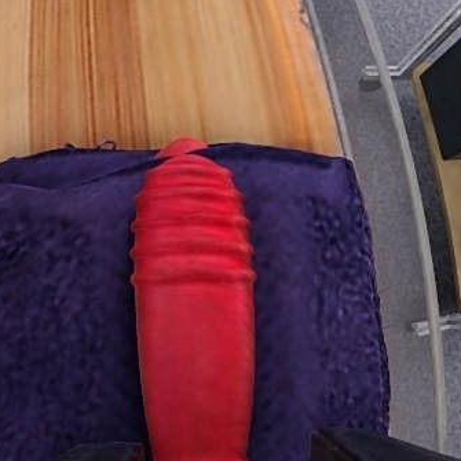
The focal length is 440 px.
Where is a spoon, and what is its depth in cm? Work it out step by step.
Pixel: (196, 369)
Edge pixels: (139, 364), (254, 359)
Span in the image = √((254 − 139)² + (364 − 359)²) = 115 px
Real span ≈ 2.1 cm
Depth = focal length × real span ÷ span in the image = 440 × 2.1 ÷ 115 = 8.0 cm
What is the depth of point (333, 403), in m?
0.087
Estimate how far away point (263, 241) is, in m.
0.089
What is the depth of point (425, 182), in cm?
73.8
